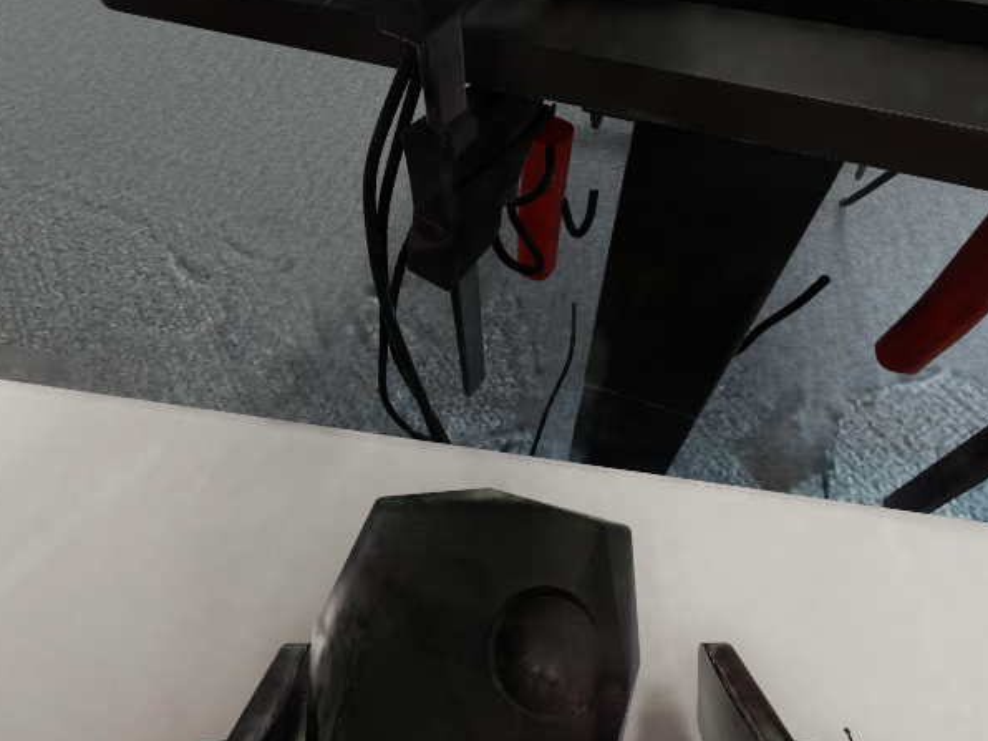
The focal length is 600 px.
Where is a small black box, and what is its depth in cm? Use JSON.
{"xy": [436, 713], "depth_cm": 10.4}
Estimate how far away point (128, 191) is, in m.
1.390
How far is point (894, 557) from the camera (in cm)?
16.5
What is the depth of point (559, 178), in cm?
30.5
